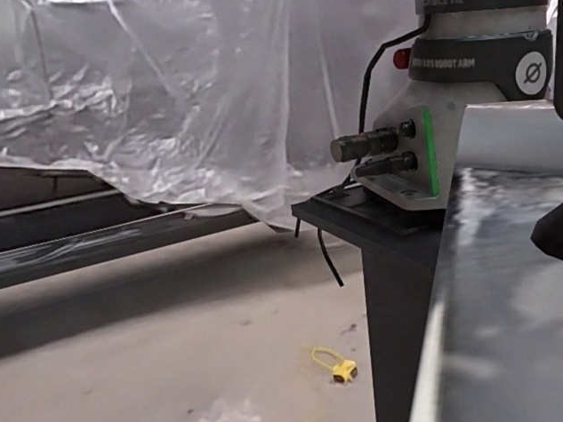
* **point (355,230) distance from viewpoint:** 62 cm
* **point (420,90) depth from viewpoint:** 59 cm
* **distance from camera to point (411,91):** 60 cm
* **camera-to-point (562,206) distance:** 15 cm
